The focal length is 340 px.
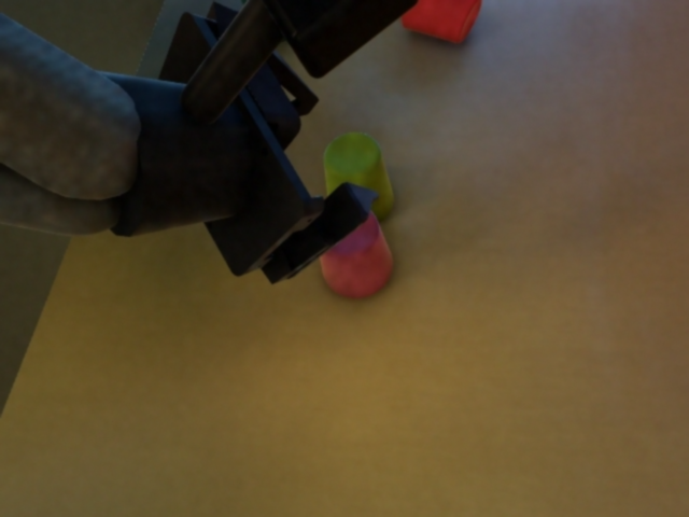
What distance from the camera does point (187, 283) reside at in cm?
38.2

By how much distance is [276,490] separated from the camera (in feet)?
0.952

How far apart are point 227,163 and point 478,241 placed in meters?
0.288

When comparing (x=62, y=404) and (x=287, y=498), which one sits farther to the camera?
(x=62, y=404)

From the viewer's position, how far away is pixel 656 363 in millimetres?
285

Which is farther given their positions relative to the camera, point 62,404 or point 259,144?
point 62,404

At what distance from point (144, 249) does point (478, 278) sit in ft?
1.262

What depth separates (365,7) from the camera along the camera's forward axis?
9.3 cm

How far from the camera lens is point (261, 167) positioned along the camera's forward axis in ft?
0.456

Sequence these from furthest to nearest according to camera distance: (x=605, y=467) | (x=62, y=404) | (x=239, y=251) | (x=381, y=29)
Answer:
1. (x=62, y=404)
2. (x=605, y=467)
3. (x=239, y=251)
4. (x=381, y=29)

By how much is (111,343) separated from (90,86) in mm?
358

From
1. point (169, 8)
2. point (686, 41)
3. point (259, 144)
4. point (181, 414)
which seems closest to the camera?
point (259, 144)

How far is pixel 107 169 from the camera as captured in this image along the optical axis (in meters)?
0.099

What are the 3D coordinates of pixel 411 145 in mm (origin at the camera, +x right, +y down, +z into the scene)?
(82, -137, 410)

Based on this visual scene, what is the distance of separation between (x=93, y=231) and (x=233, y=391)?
0.820 ft

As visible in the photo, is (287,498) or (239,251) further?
(287,498)

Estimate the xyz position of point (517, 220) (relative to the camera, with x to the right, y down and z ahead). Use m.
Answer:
(0.181, -0.040, 0.353)

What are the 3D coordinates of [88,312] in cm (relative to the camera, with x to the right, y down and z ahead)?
(-29.3, 6.2, 38.6)

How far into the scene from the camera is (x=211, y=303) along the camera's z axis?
0.368 m

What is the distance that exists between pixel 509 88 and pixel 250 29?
1.388 ft

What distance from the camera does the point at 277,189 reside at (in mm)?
137

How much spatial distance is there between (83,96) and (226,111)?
0.049 metres

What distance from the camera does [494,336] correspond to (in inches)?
12.30
